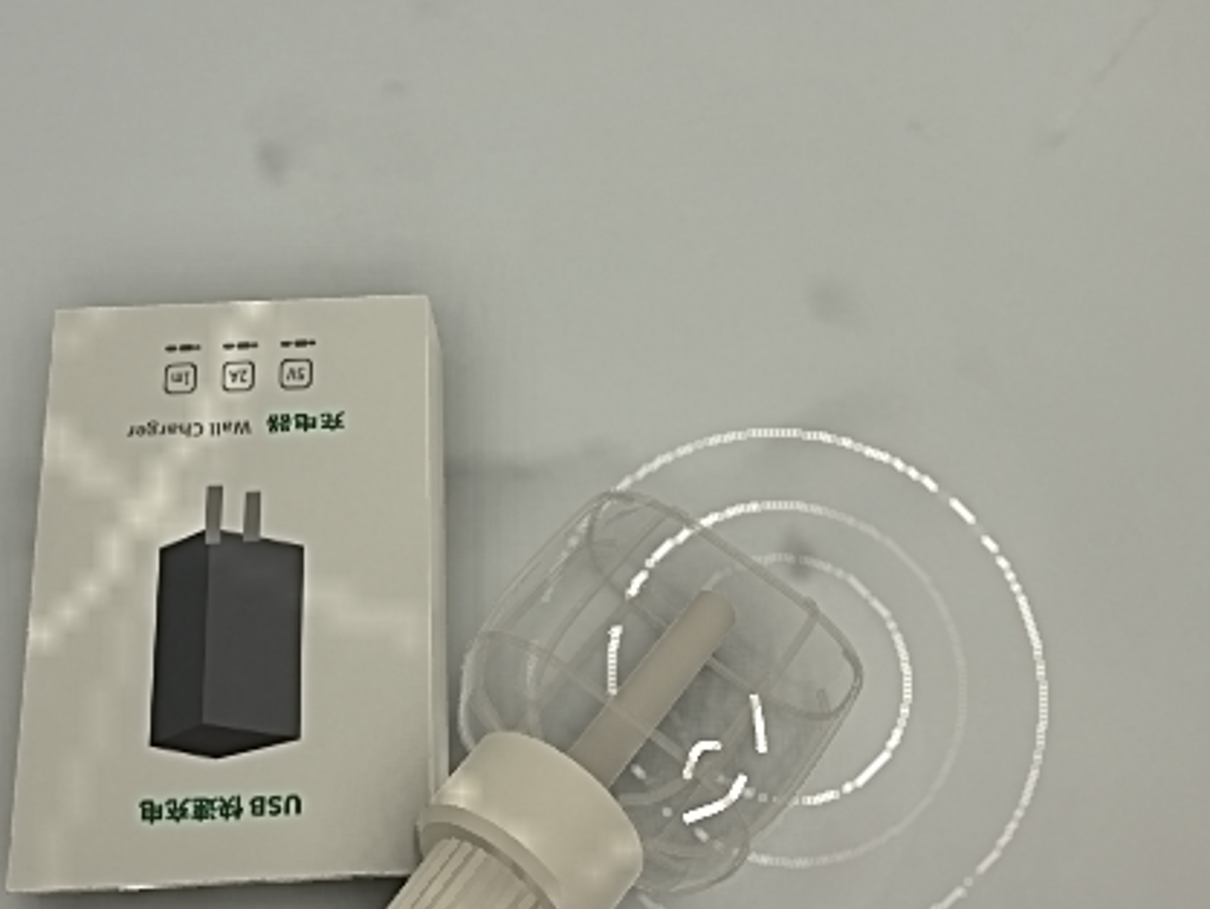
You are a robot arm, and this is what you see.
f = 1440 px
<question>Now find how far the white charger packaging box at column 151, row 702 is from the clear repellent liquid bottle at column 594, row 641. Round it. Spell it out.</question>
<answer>Two inches</answer>
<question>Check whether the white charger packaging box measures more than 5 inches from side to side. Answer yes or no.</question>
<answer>No</answer>
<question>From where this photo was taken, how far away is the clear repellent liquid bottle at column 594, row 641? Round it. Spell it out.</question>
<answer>Seven inches</answer>
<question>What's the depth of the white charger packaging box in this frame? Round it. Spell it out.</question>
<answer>Seven inches</answer>
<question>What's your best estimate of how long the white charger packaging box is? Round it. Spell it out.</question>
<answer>Three inches</answer>
